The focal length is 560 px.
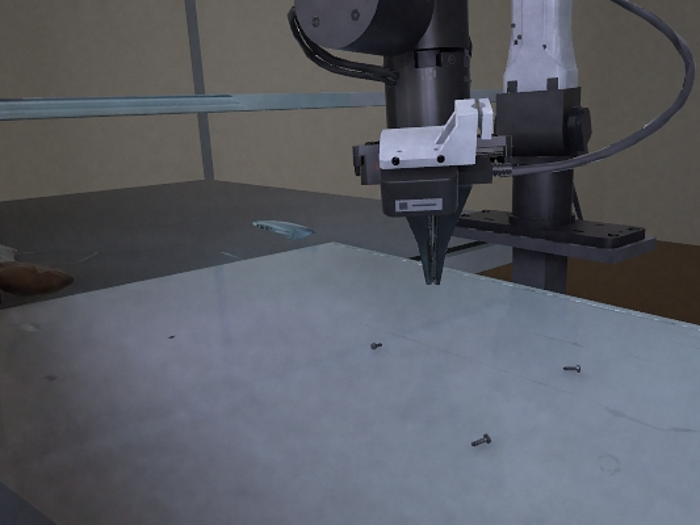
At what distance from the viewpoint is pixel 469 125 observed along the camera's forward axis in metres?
0.289

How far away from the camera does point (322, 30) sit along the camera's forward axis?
12.02 inches

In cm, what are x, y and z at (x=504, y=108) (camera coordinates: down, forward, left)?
(-15.4, 56.5, -15.5)

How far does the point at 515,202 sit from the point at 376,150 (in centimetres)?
29.6

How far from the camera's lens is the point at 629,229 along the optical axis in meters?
0.560

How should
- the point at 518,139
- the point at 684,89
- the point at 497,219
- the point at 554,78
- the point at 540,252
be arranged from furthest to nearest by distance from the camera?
the point at 497,219 > the point at 540,252 > the point at 518,139 > the point at 554,78 > the point at 684,89

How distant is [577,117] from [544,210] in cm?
9.8

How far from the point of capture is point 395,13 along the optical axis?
0.980 ft

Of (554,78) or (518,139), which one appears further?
(518,139)

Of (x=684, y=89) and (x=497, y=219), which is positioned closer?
(x=684, y=89)

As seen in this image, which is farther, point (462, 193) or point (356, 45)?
point (462, 193)

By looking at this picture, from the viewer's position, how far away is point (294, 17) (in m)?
0.321

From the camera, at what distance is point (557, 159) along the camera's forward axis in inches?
22.73

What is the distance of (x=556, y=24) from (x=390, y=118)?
253 millimetres

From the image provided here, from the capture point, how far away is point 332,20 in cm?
30.0

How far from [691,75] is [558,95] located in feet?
0.670

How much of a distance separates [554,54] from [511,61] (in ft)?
0.136

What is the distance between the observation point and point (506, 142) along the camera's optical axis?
0.354 m

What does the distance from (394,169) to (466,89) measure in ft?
0.322

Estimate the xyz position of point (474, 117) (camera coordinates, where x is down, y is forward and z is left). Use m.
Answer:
(-0.073, 0.286, -0.063)

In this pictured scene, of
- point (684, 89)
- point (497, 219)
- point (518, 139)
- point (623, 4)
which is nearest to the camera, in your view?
point (684, 89)

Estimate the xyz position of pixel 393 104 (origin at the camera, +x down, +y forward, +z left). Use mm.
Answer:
(-104, 371, -28)

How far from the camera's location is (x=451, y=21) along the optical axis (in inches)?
13.77
